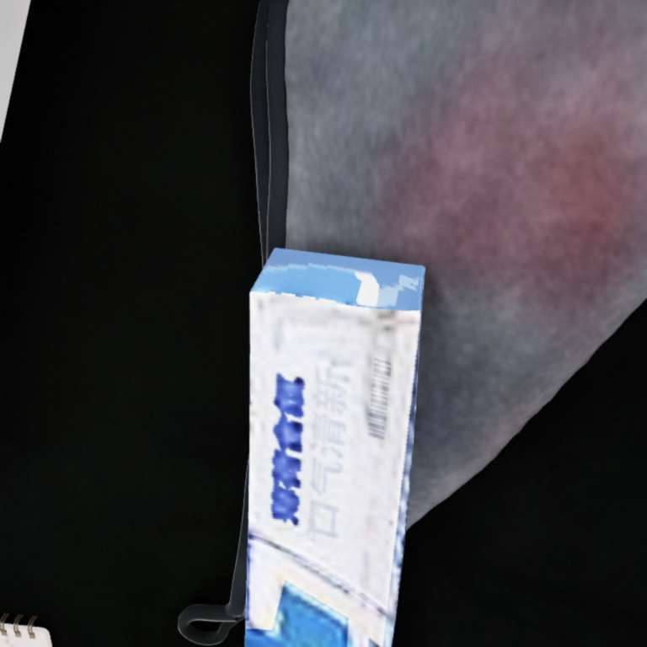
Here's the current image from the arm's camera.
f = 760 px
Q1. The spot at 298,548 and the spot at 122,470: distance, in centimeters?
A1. roughly 11.3 cm

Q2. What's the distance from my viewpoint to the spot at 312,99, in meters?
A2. roughly 0.272 m

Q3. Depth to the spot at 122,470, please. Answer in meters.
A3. roughly 0.349 m

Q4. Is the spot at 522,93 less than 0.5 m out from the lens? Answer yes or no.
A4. yes

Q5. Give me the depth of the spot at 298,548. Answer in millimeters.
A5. roughly 274 mm

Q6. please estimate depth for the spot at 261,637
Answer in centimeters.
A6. roughly 29.2 cm

